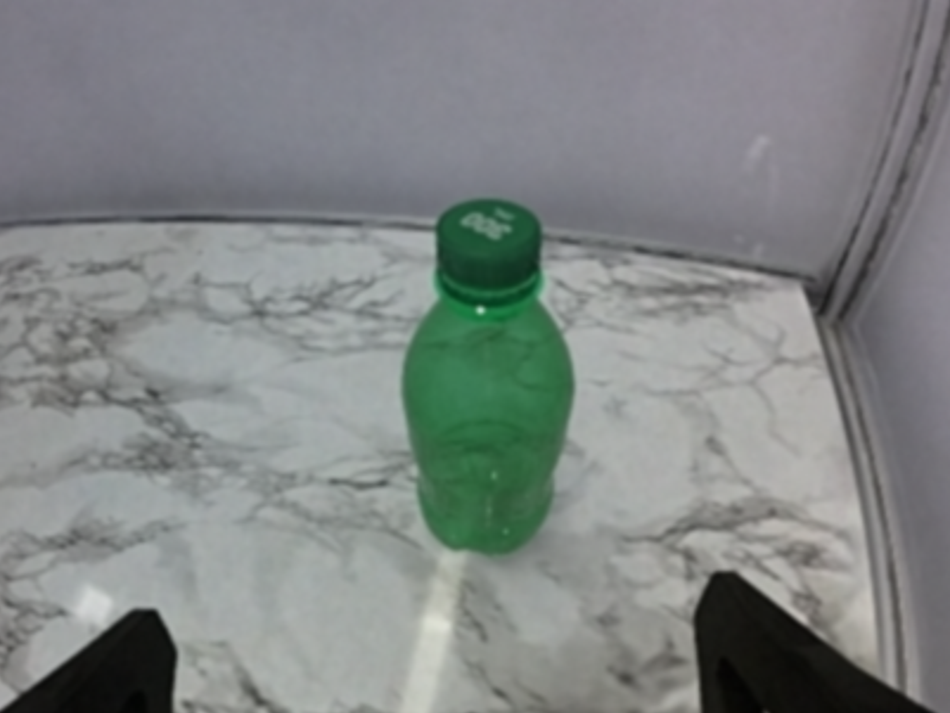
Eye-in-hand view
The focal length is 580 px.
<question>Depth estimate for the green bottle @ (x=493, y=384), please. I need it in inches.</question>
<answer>7 in.</answer>
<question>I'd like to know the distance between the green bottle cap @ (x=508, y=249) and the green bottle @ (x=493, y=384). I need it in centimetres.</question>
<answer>4 cm.</answer>
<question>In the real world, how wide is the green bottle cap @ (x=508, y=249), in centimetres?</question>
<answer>3 cm.</answer>
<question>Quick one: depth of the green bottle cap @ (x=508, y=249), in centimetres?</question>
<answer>14 cm.</answer>
